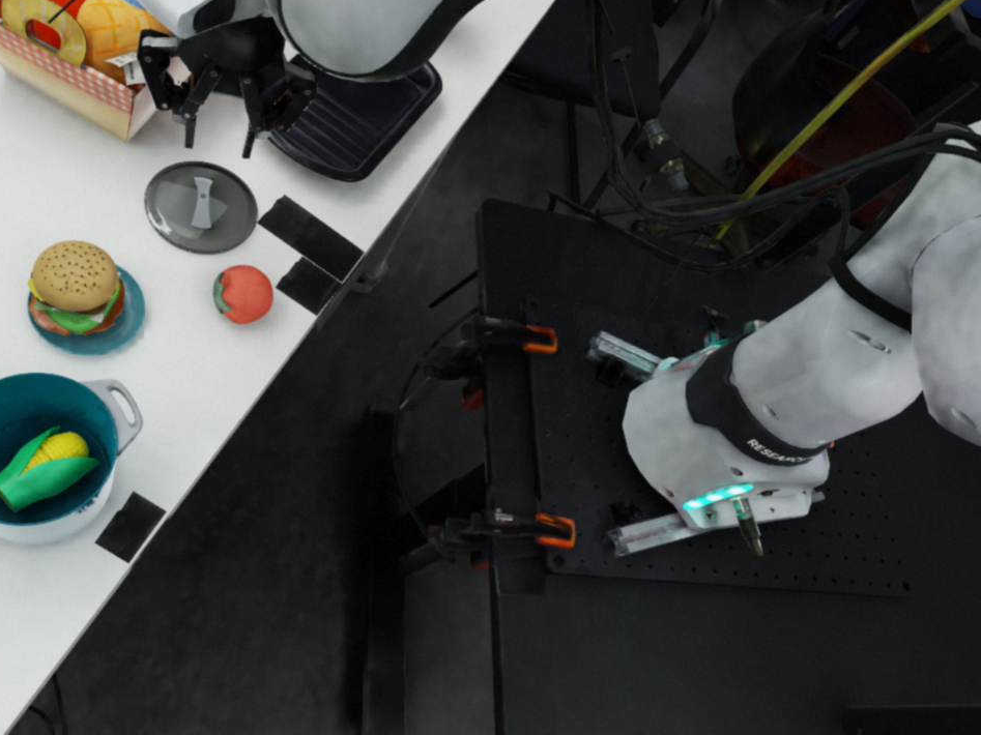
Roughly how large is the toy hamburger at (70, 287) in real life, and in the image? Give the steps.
Actual size ≈ 7.8 cm
Endpoints: (30, 289), (124, 285)
Size in the image = sqrt((124 - 30)^2 + (289 - 285)^2) = 94 px
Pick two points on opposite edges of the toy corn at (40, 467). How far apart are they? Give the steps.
Actual size ≈ 4.4 cm
Endpoints: (25, 445), (58, 492)
Size in the image = sqrt((58 - 25)^2 + (492 - 445)^2) = 57 px
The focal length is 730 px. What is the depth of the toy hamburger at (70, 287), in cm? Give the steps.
Distance from the camera = focal length * actual size / size in the image = 730 * 7.8 / 94 = 60.6 cm
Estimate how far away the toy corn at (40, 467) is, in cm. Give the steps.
Distance from the camera = focal length * actual size / size in the image = 730 * 4.4 / 57 = 56.4 cm
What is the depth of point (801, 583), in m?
0.763
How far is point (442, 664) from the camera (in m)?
1.387
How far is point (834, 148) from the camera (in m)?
1.813
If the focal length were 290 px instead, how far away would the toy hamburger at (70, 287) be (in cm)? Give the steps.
Distance from the camera = focal length * actual size / size in the image = 290 * 7.8 / 94 = 24.1 cm
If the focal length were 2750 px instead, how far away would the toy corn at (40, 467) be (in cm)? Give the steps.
Distance from the camera = focal length * actual size / size in the image = 2750 * 4.4 / 57 = 212.3 cm
